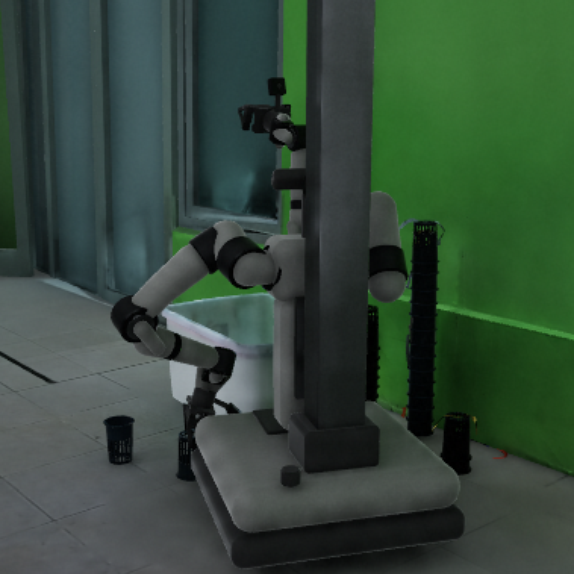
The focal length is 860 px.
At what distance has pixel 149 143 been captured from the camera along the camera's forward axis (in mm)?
3651

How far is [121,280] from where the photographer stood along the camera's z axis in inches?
157.70

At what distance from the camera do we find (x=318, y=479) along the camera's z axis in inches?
66.25

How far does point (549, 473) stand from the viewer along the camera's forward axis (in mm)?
2196

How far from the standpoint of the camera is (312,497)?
1648mm

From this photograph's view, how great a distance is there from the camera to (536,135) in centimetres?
219.1

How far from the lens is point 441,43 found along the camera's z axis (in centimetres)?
238.0

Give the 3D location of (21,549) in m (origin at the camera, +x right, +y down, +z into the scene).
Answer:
(-0.561, 0.555, 1.800)

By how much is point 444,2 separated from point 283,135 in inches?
25.69

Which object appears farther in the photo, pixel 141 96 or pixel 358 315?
pixel 141 96

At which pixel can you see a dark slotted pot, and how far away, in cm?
(121, 432), 220.6 cm

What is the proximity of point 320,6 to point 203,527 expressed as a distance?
3.670 ft

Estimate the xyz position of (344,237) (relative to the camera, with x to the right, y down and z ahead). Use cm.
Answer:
(10.9, -9.5, 164.2)

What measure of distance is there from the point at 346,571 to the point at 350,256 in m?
0.634

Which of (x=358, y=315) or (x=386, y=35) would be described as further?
(x=386, y=35)

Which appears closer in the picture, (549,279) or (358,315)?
(358,315)

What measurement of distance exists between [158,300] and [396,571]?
74.0 cm

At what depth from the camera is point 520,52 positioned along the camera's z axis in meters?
2.199
